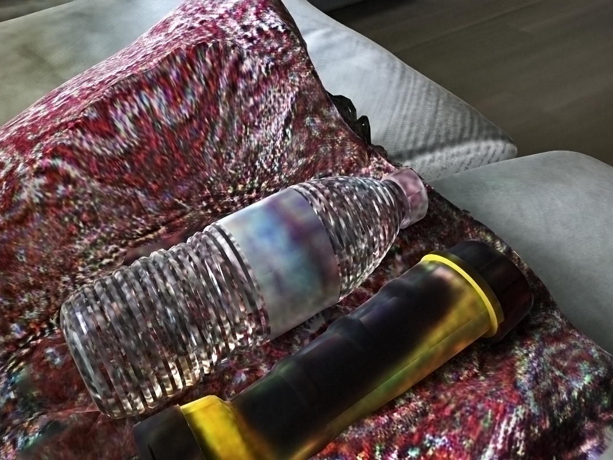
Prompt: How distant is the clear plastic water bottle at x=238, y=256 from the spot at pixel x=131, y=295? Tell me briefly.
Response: Roughly 4.9 cm.

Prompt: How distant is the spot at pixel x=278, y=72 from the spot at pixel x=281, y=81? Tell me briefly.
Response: Roughly 0.5 cm.

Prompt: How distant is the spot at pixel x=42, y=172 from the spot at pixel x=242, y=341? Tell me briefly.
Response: Roughly 15.1 cm.

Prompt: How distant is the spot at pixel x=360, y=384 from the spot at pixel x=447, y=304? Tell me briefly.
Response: Roughly 5.4 cm.

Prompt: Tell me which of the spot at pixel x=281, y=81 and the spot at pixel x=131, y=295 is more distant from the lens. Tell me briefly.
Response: Farther: the spot at pixel x=281, y=81

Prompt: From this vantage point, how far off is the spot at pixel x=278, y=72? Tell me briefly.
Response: The depth is 35.5 cm.

